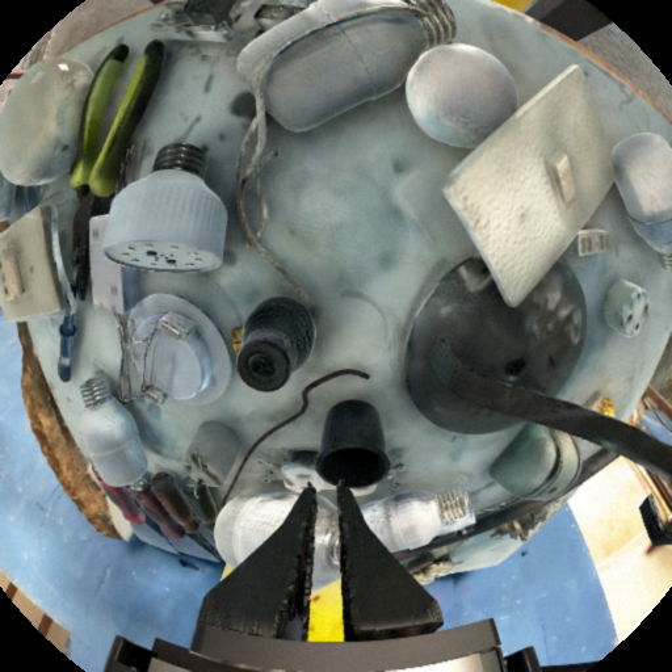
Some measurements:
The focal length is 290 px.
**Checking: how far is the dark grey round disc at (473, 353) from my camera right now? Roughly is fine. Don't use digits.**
fourteen centimetres

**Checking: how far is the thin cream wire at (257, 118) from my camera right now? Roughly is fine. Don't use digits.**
eight centimetres

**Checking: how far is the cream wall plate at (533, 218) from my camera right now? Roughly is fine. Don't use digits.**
nine centimetres

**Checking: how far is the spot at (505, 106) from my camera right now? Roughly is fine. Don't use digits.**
seven centimetres

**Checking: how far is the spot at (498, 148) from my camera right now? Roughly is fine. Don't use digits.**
seven centimetres

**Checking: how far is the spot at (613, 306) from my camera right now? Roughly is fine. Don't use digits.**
twelve centimetres

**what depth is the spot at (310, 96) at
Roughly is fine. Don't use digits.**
seven centimetres

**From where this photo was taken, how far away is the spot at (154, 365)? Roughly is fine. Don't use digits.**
fifteen centimetres

